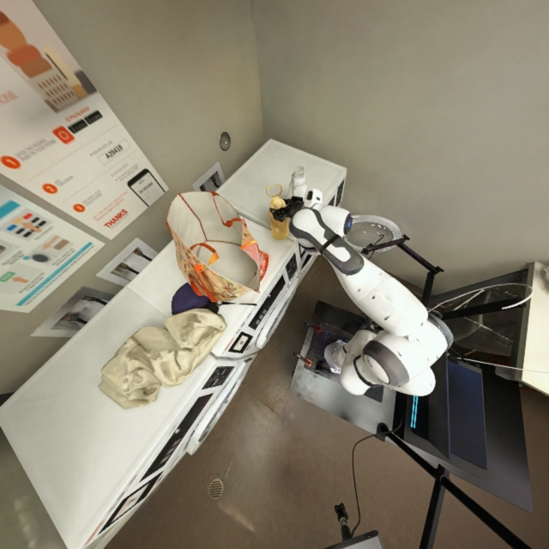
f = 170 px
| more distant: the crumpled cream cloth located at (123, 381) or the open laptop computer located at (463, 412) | The open laptop computer |
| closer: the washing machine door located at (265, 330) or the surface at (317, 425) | The washing machine door located at (265, 330) |
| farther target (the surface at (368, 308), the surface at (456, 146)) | The surface at (456, 146) |
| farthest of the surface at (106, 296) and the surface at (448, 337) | The surface at (106, 296) |
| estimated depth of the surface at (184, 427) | 75.4 centimetres |
